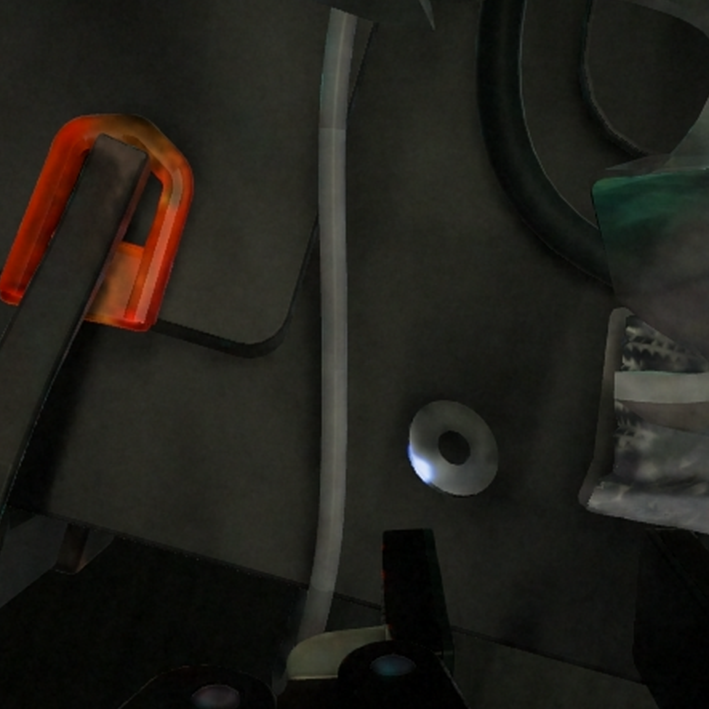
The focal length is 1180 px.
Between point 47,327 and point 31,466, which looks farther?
point 31,466

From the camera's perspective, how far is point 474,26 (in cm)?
24.2

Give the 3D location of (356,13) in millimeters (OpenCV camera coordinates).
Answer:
(0, -43, 148)

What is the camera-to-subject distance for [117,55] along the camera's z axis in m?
0.228

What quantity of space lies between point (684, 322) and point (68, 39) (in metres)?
0.139

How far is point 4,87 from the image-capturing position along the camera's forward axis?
0.227 m

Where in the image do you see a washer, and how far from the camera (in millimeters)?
(471, 429), 238 millimeters

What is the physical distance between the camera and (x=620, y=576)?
240 mm

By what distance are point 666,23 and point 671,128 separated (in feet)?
0.069

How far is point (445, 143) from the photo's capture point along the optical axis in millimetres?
241

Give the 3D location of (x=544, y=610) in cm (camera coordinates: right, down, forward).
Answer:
(3.9, 5.3, 24.0)

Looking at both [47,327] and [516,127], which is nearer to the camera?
[47,327]

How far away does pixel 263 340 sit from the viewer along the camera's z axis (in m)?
0.227

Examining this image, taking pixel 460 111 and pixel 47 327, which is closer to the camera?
pixel 47 327

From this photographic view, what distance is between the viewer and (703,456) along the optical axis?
0.235m

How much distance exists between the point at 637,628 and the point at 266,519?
9.2cm

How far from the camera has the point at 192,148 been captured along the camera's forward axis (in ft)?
0.747
